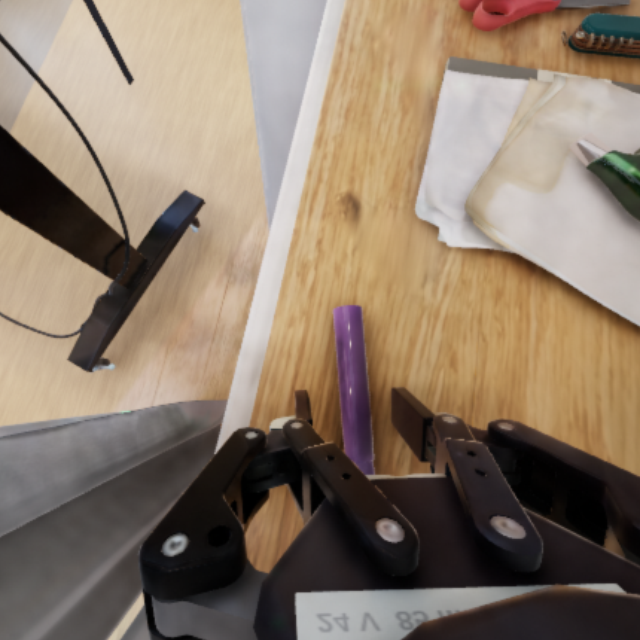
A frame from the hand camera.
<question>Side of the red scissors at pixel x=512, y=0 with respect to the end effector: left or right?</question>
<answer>Right</answer>
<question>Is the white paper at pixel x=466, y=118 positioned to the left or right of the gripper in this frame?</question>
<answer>Right</answer>
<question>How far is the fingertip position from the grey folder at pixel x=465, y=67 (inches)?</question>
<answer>10.9 inches</answer>
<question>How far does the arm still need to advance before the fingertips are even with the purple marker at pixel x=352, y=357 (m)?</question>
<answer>0.011 meters</answer>
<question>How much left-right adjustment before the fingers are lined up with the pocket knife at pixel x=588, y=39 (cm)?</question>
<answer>Right: 20.0 centimeters</answer>
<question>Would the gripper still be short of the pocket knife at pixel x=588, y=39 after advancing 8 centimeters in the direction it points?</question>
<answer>Yes</answer>
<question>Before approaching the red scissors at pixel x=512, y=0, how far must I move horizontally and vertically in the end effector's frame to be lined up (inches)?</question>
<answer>Right: 5.9 inches, then up: 11.6 inches</answer>
